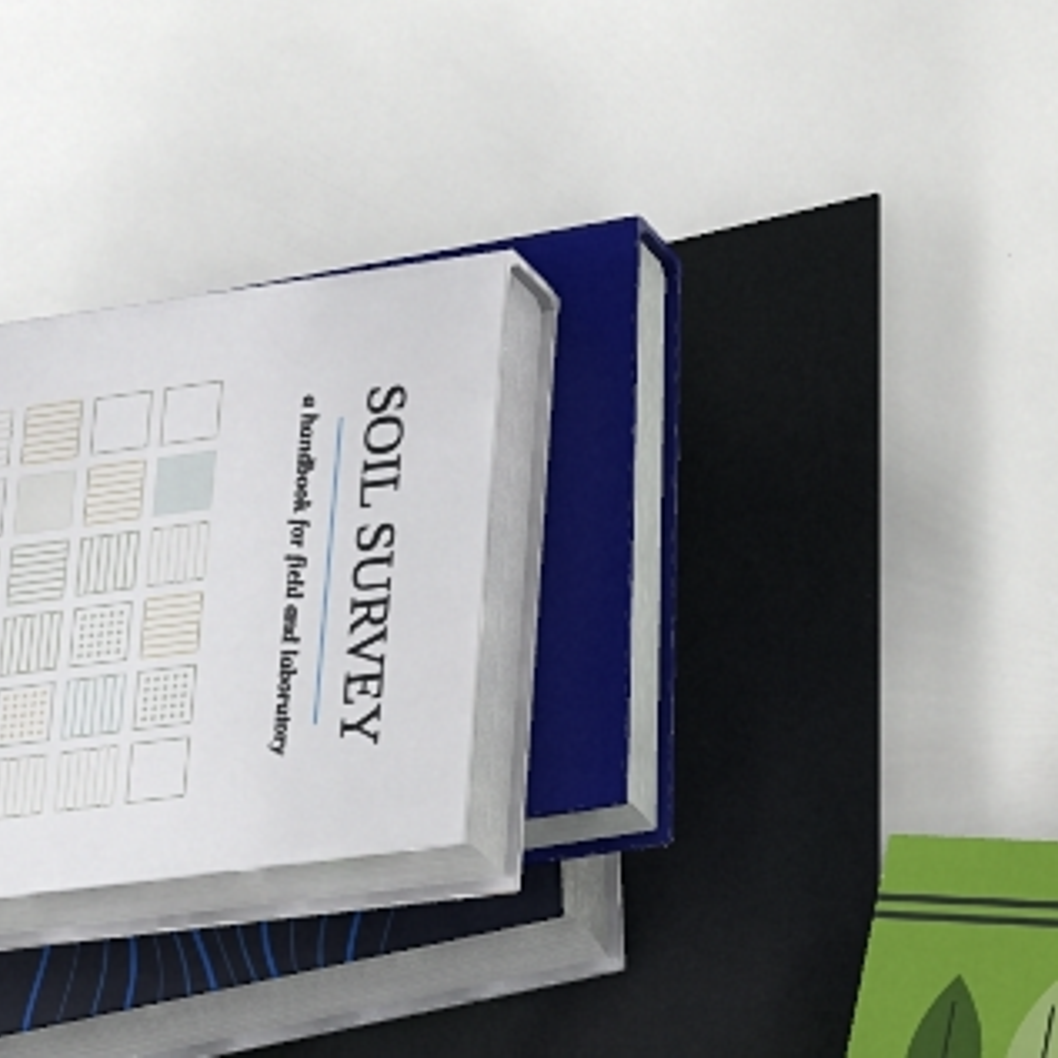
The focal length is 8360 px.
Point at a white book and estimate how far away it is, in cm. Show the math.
Position in the image: (332, 642)
Endpoints: (97, 310), (167, 931)
Apparent size = √((167 - 97)² + (931 - 310)²) = 625 px
Real size ≈ 18.3 cm
Depth = focal length × real size / apparent size = 8360 × 18.3 / 625 = 244.8 cm
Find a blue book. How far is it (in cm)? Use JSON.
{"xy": [572, 796], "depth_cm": 228.9}
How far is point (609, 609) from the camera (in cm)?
231.1
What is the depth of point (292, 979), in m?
2.367
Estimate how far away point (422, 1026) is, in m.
2.374
